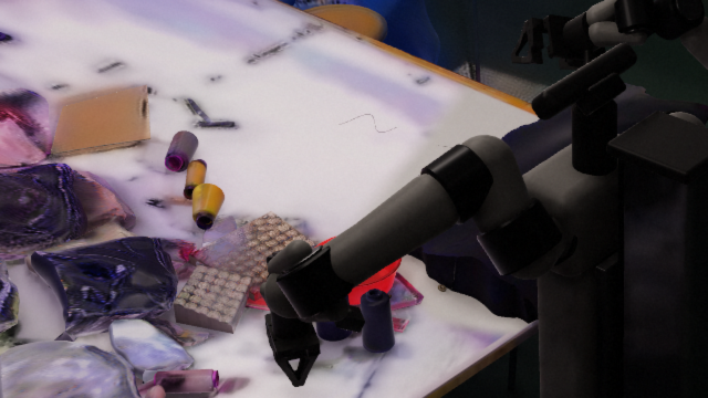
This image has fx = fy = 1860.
- depth reading for the tan rectangular block at [114, 117] (m): 3.63
- d(the dark purple packet at [133, 290], point [89, 113]) (m): 0.71
- point [657, 154] ↔ the tan rectangular block at [114, 117] distance (m): 1.54
- point [405, 323] camera distance (m): 2.97
- the dark purple packet at [133, 290] depth (from camera) (m): 3.03
- farther of point [682, 164] and point [89, 113]: point [89, 113]
- point [687, 16] observed depth (m): 2.67
- estimated depth of point [76, 320] (m): 2.99
